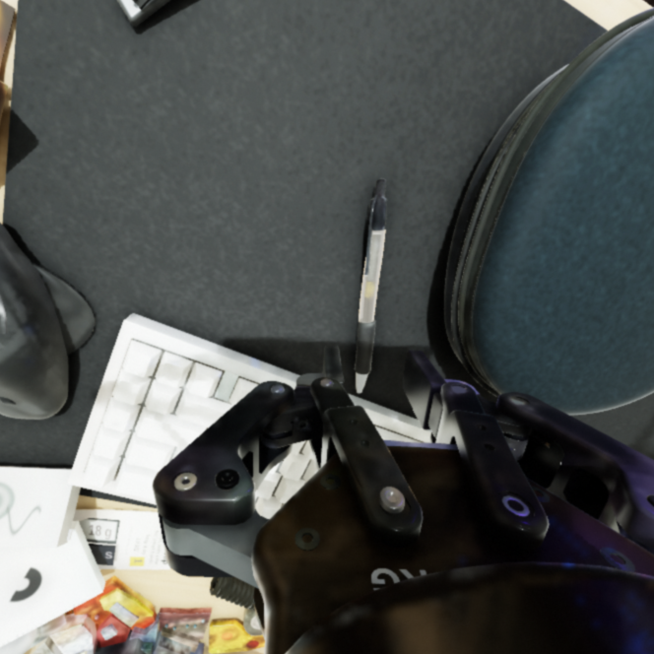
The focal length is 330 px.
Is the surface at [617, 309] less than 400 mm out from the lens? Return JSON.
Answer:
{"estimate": true}
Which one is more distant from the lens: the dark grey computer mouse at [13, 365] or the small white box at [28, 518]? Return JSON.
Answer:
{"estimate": "small white box"}
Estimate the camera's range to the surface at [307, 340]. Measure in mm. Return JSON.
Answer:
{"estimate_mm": 227}
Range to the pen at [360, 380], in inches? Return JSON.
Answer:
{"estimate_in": 9.3}
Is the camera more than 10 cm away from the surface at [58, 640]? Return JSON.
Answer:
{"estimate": true}
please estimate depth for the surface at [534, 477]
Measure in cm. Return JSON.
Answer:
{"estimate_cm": 11.7}
